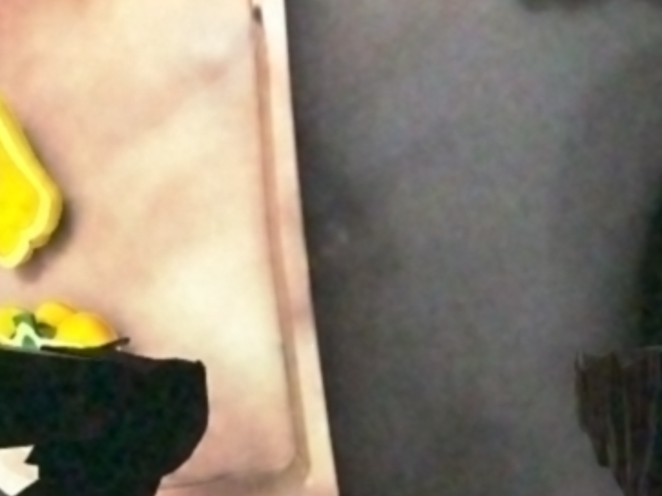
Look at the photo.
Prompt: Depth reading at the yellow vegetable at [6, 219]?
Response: 5.4 in, roughly.

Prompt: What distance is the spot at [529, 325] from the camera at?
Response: Looks like 5.7 in.

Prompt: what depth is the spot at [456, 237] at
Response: About 5.7 in.

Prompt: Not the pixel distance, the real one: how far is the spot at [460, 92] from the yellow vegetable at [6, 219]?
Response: Estimated: 5.8 in.

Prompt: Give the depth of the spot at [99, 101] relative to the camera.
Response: Looks like 5.9 in.

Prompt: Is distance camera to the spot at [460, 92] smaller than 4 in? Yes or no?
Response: no

